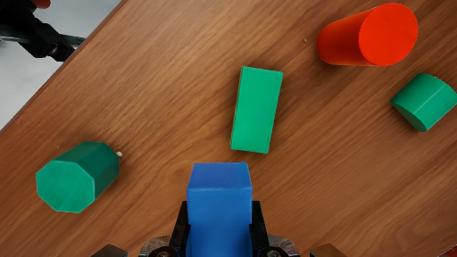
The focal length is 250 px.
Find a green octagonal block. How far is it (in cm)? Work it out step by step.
Location: (77, 169)
Edge pixels: (58, 156), (98, 196)
Size in the image = √((98 - 58)² + (196 - 156)²) = 57 px
Physical size ≈ 3.7 cm
Depth = focal length · physical size / size in the image = 250 · 3.7 / 57 = 16.2 cm
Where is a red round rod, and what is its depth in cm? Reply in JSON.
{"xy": [392, 34], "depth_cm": 12.6}
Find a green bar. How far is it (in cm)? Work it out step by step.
Location: (259, 125)
Edge pixels: (250, 151), (262, 68)
Size in the image = √((262 - 250)² + (151 - 68)²) = 84 px
Physical size ≈ 6.1 cm
Depth = focal length · physical size / size in the image = 250 · 6.1 / 84 = 18.2 cm
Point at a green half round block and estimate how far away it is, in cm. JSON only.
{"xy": [420, 94], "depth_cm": 18.2}
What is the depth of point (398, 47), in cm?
12.7
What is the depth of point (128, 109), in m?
0.195
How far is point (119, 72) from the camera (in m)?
0.188
